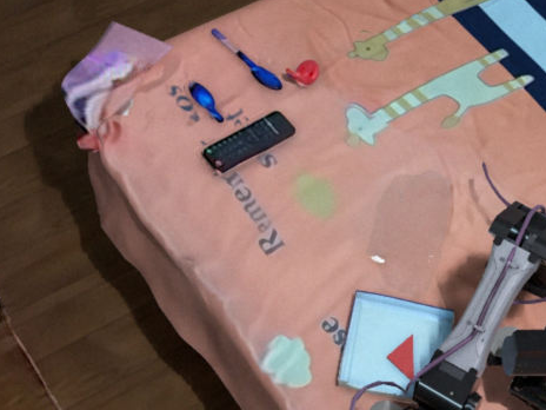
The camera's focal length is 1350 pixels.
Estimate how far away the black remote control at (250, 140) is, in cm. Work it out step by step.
Real size ≈ 16.6 cm
Edge pixels: (209, 163), (288, 121)
Size in the image = √((288 - 209)² + (163 - 121)²) = 89 px
Distance = focal length · real size / size in the image = 1350 · 16.6 / 89 = 251.8 cm
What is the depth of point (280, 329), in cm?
218.6
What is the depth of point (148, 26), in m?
3.209
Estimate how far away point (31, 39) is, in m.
3.171
